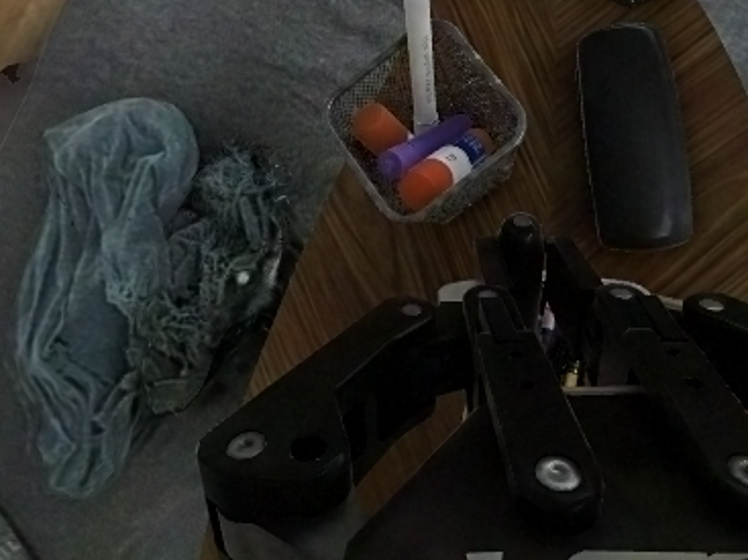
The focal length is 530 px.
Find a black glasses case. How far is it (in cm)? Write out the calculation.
Position in the image: (651, 198)
Edge pixels: (620, 22), (646, 252)
Size in the image = √((646 - 620)² + (252 - 22)²) = 231 px
Physical size ≈ 15.8 cm
Depth = focal length × physical size / size in the image = 530 × 15.8 / 231 = 36.3 cm
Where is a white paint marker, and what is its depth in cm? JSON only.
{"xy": [418, 66], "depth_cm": 32.3}
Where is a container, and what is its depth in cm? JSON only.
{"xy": [380, 198], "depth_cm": 30.8}
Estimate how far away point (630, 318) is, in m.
0.115
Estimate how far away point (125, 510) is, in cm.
90.9
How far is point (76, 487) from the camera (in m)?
0.891
